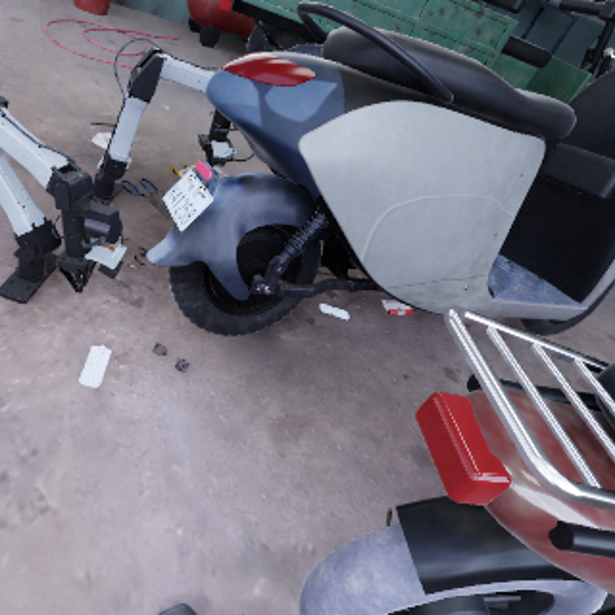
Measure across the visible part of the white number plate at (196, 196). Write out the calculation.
Real span ≈ 8.9 cm
Opposite edges: (172, 214), (202, 184)
Apparent span = √((202 - 172)² + (214 - 184)²) = 42 px
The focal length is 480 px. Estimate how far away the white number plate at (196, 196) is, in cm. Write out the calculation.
Distance = focal length · real span / apparent span = 480 · 8.9 / 42 = 101.7 cm
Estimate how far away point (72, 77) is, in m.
2.22
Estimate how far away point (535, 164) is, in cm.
117.4
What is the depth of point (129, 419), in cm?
96.5
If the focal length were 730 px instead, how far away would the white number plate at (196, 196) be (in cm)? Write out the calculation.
Distance = focal length · real span / apparent span = 730 · 8.9 / 42 = 154.7 cm
